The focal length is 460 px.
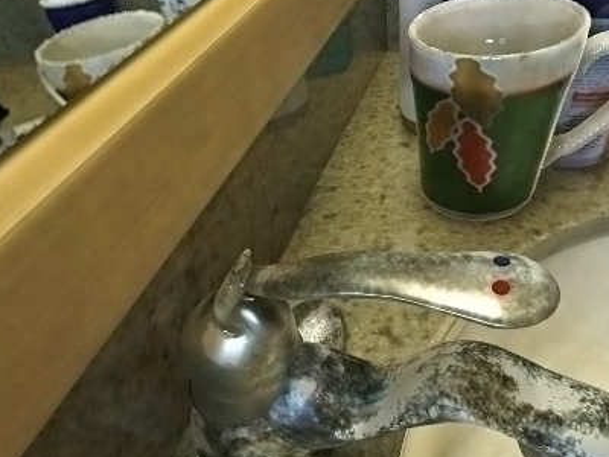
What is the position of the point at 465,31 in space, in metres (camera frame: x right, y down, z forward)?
(0.102, -0.120, 0.312)

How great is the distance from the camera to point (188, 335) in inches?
6.45

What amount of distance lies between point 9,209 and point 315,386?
0.112 m

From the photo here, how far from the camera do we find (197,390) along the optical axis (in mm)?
179

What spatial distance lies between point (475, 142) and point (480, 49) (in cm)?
8.4

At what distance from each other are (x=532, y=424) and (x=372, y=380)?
0.062 m

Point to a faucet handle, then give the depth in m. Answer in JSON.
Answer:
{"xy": [238, 317], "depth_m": 0.149}

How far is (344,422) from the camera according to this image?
16.2 centimetres

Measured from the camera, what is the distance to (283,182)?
311 millimetres

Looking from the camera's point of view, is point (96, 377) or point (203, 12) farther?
point (203, 12)

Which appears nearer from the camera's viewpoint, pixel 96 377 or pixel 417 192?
pixel 96 377

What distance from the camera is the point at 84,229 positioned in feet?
0.538

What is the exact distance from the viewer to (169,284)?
206 millimetres

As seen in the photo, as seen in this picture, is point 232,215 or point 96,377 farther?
point 232,215

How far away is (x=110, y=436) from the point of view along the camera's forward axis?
0.176m

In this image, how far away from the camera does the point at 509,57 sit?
233 millimetres

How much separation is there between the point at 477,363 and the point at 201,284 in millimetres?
140

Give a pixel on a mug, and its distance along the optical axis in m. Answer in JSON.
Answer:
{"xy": [463, 51], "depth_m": 0.317}

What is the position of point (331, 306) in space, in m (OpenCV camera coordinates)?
(0.016, 0.046, 0.262)
